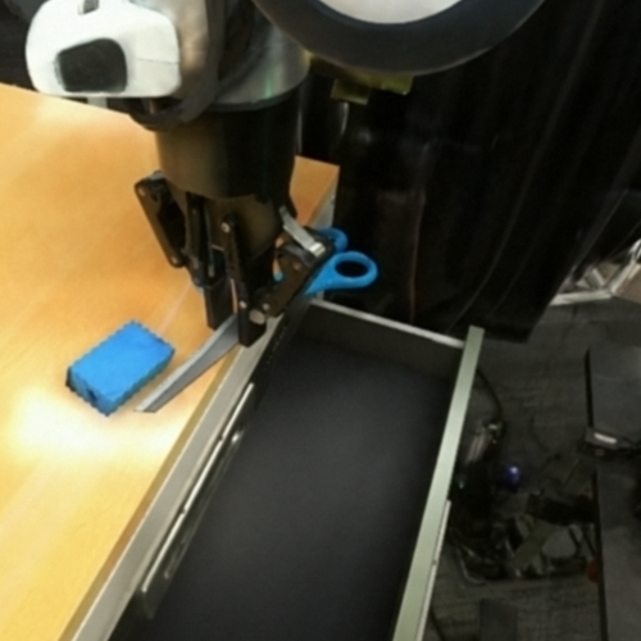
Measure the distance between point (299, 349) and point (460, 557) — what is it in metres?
0.772

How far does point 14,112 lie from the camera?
74.2 centimetres

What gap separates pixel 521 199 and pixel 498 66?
1.138 feet

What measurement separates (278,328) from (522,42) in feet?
3.066

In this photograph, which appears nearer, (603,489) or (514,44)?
(603,489)

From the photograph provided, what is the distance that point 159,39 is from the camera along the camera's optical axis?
0.283m

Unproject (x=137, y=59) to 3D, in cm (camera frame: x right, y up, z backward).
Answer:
(-7.9, 11.2, -29.0)

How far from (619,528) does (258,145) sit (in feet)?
1.512

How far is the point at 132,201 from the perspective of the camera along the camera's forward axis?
25.30 inches

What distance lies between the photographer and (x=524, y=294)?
1.770m

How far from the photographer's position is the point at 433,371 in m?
0.795

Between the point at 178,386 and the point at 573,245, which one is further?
the point at 573,245

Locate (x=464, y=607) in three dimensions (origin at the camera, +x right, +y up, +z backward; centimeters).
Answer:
(27.6, -55.0, -128.8)

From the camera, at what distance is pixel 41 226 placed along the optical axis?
1.984 ft

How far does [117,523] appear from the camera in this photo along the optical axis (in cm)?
40.6

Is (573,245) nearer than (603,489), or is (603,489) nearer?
(603,489)

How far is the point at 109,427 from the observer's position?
456 mm

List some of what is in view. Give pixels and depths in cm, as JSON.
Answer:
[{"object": "blue-handled scissors", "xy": [194, 366], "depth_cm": 42.4}]
